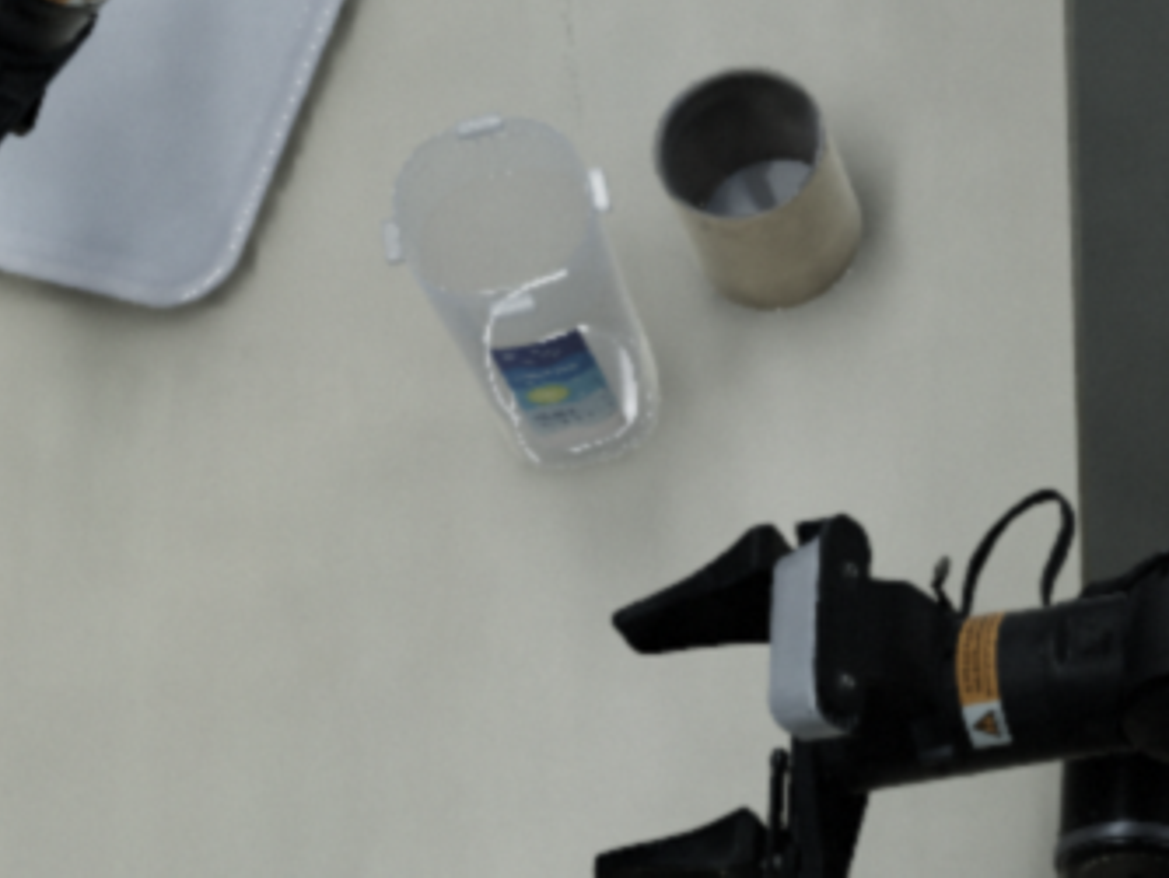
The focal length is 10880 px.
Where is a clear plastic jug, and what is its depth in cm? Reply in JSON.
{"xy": [526, 337], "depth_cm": 424.8}
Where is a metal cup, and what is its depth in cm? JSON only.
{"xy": [761, 173], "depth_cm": 439.1}
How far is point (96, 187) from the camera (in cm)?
447.7
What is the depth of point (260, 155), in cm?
445.1
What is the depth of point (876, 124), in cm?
439.7
